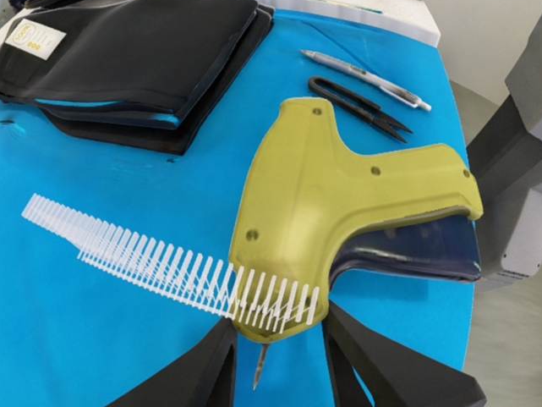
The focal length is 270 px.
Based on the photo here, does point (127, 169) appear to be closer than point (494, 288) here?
Yes

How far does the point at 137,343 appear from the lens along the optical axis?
0.141m

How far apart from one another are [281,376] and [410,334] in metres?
0.087

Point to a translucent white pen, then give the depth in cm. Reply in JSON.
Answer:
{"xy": [378, 81], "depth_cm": 22.8}

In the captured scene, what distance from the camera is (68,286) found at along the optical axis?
15.5cm

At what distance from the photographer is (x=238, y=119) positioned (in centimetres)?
21.6

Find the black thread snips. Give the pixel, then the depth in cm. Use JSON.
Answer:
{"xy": [366, 116], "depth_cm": 20.8}

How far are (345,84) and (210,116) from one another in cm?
13.2

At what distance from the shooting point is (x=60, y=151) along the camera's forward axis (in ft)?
0.691

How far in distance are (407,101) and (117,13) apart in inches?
13.94

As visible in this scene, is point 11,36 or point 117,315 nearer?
point 117,315

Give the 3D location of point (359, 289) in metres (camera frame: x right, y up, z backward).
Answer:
(0.057, -0.054, -0.157)

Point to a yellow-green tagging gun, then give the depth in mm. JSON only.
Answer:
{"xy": [298, 213], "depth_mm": 109}

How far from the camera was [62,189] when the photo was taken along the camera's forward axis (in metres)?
0.191

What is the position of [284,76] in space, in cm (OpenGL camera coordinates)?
(1.4, 12.3, -24.0)

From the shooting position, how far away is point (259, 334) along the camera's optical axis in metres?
0.092

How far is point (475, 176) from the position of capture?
544mm

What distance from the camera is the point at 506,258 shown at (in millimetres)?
529

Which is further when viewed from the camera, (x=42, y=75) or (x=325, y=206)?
(x=42, y=75)

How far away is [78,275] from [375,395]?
202 millimetres
